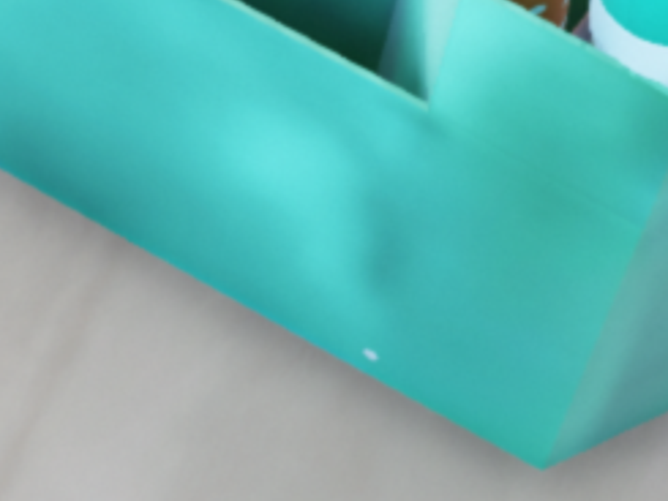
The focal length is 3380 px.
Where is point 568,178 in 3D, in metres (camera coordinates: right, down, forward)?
(0.028, -0.009, 0.409)

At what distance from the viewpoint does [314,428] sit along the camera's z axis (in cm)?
45.7

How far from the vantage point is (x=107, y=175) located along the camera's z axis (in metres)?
0.459

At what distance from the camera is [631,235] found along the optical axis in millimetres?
411

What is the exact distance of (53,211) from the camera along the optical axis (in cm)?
47.0

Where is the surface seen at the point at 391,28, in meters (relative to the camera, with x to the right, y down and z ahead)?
(0.008, -0.029, 0.445)

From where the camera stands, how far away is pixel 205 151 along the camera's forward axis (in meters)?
0.442

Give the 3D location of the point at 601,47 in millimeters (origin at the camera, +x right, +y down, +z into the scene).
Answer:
(31, -24, 392)

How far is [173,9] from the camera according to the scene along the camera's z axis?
423mm

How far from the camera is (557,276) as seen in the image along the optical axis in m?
0.424

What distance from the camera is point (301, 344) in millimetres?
464

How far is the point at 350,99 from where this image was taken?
0.418 m

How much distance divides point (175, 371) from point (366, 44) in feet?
0.169
